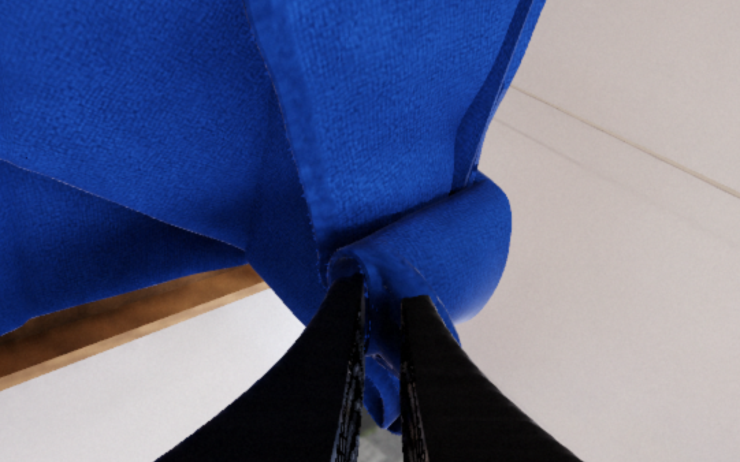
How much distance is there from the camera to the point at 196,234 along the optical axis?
0.183m

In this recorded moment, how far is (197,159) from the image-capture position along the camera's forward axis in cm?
15.7

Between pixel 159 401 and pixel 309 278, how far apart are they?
0.206 m

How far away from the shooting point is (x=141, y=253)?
0.570ft

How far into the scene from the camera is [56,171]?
143 millimetres

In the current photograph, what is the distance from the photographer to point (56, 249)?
164mm

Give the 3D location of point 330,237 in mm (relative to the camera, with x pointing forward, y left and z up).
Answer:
(108, 10, -2)

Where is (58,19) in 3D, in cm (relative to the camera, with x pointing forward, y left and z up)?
(12.1, 8.4, 5.7)

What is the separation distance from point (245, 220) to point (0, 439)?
7.35 inches

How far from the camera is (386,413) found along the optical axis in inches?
6.36

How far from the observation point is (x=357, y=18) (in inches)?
3.33

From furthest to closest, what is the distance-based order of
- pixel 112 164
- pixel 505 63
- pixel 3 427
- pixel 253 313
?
pixel 253 313
pixel 3 427
pixel 112 164
pixel 505 63

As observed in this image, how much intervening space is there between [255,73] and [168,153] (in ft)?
0.132

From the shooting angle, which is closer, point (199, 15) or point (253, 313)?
point (199, 15)

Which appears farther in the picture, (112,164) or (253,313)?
(253,313)

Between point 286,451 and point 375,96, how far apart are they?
2.86 inches

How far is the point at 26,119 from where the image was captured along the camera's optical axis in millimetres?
133

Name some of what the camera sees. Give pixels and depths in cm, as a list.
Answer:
- wooden tray wall (32, 358): 19.2 cm
